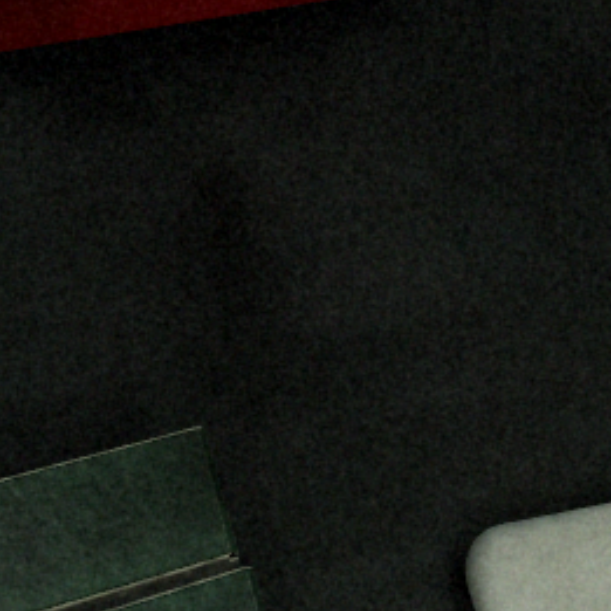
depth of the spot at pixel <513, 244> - 23.3cm
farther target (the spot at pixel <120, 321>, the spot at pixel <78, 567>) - The spot at pixel <120, 321>
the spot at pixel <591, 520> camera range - 19.1cm
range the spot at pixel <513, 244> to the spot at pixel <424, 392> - 4.4cm
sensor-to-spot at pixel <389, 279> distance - 22.5cm
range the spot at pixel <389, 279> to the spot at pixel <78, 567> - 10.0cm
